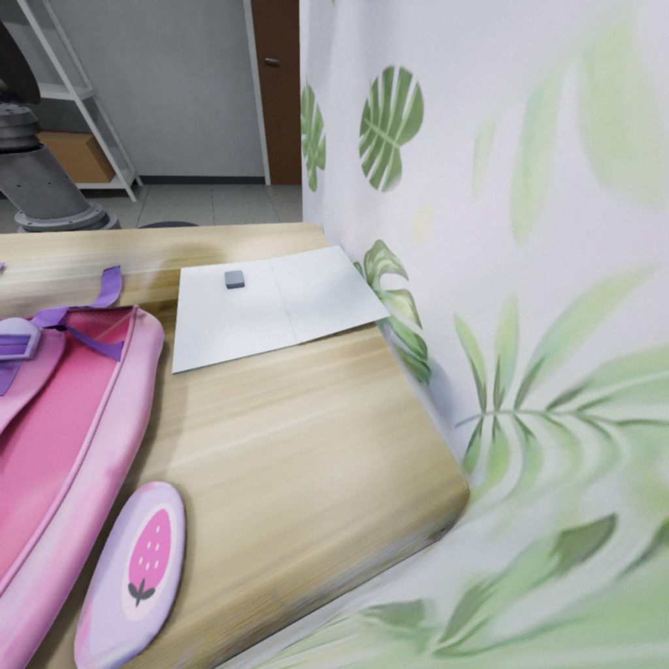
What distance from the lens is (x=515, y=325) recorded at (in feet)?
0.638

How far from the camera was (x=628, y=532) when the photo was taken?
8.9 cm

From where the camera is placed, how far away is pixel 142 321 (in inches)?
9.04

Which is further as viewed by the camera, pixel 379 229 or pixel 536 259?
pixel 379 229

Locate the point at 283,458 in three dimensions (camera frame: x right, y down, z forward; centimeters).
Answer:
(-5.0, 12.3, 20.8)

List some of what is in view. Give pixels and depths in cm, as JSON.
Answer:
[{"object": "purple charm pouch", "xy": [140, 598], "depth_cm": 13.7}, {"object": "white folded paper", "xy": [258, 315], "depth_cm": 31.5}]

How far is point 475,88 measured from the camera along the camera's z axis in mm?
185

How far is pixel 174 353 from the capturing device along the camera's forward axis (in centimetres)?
26.1

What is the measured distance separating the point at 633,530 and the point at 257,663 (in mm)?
192

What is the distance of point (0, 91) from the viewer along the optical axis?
0.303 m

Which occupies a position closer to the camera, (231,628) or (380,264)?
(231,628)

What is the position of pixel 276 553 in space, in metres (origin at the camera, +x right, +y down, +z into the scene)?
(-0.047, 0.174, 0.167)

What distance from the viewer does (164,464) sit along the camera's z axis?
0.194 meters

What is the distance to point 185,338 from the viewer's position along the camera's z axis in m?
0.276

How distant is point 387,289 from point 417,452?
243 millimetres

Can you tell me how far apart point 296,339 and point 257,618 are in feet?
0.794

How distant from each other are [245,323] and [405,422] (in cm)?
25.0

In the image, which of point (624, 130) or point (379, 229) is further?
point (379, 229)
